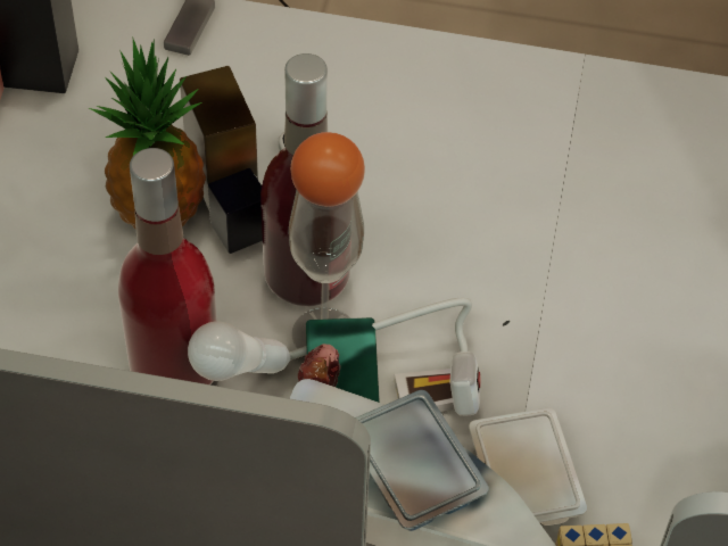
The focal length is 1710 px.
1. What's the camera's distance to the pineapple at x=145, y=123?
approx. 1.51 metres
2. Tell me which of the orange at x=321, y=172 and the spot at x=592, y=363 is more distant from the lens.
the spot at x=592, y=363
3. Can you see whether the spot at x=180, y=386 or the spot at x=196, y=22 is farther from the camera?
the spot at x=196, y=22
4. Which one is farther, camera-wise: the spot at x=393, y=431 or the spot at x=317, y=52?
the spot at x=317, y=52
